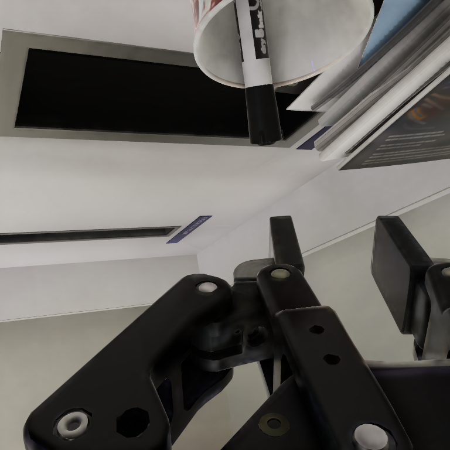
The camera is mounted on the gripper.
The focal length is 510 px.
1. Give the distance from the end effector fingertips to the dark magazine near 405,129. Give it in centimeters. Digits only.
21.4
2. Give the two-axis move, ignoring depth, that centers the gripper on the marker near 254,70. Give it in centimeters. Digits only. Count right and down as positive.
-2.2, -3.8
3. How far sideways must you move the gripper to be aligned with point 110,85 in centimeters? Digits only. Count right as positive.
-16.3
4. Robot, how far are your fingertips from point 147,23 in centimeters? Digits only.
26.7
